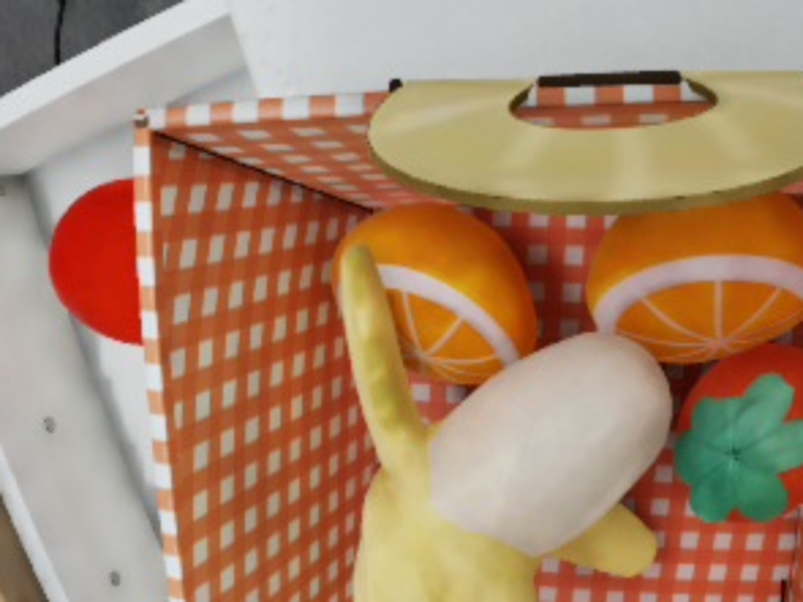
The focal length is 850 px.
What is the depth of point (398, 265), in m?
0.198
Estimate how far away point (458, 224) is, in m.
0.204
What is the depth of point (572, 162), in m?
0.121
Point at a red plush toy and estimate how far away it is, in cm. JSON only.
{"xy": [785, 431], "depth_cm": 18.5}
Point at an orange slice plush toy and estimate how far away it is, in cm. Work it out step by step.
Location: (445, 298)
Endpoints: (362, 223), (518, 359)
Size in pixels = sqrt((518 - 362)^2 + (359 - 223)^2) = 207 px
True size: about 5.0 cm
Depth = focal length * true size / size in pixels = 850 * 5.0 / 207 = 20.5 cm
